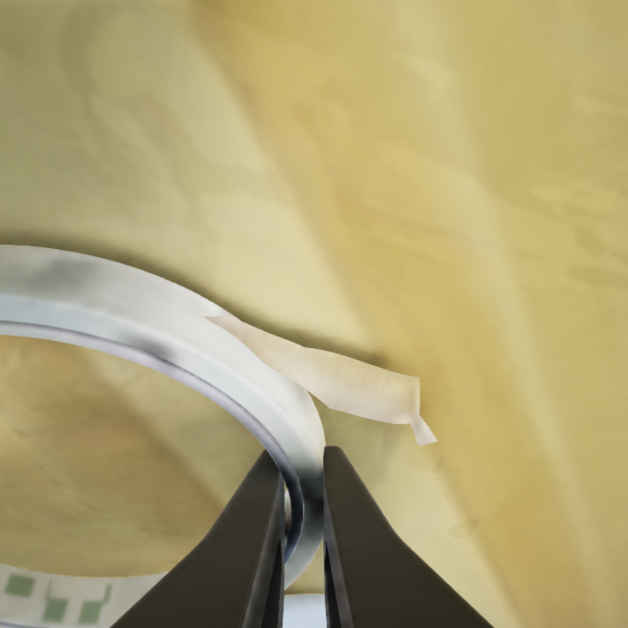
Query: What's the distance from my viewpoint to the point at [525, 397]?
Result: 12.3cm
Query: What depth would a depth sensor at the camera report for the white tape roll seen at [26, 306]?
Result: 8.0cm
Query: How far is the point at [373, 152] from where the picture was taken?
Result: 9.1cm
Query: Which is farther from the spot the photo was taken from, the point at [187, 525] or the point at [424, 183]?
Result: the point at [187, 525]
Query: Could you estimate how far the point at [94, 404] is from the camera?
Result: 12.2cm
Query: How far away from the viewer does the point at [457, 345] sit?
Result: 11.4cm
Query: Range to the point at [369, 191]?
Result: 9.5cm
